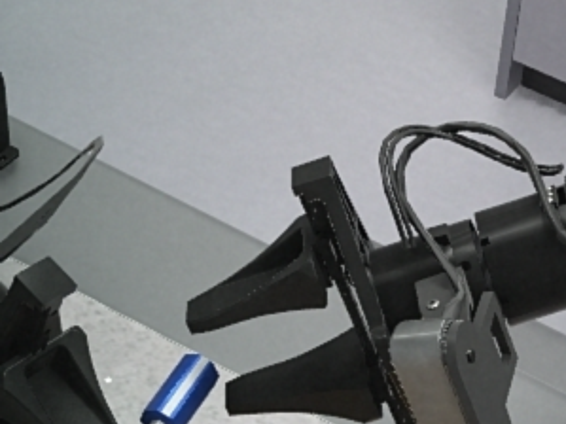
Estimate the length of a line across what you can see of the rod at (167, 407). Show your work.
True size ≈ 2.1 cm
Endpoints: (153, 397), (189, 423)
Apparent size = √((189 - 153)² + (423 - 397)²) = 44 px
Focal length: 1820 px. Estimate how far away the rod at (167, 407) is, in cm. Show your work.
Depth = focal length · true size / apparent size = 1820 · 2.1 / 44 = 86.9 cm
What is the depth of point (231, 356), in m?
1.21
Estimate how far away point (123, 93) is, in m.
2.52
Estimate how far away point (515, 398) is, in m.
1.21
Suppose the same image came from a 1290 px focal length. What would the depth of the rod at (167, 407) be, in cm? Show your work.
Depth = focal length · true size / apparent size = 1290 · 2.1 / 44 = 61.6 cm
